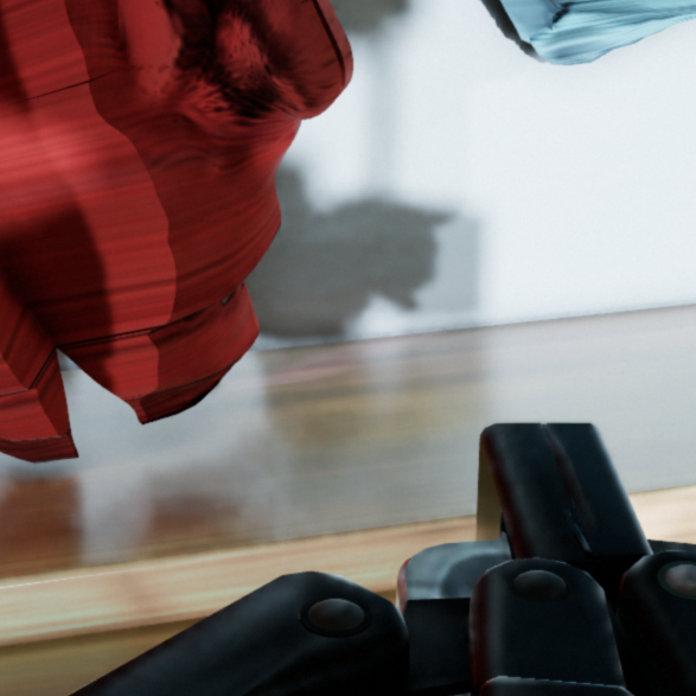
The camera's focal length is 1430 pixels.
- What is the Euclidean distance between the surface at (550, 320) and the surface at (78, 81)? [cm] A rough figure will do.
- 18cm
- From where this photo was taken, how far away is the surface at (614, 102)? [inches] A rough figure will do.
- 16in
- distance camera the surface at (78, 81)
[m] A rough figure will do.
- 0.27m
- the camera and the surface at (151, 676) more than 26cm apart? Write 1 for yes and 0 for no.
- 0
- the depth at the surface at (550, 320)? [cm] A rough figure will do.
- 41cm
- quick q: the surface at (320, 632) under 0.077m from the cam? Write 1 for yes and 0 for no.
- 0
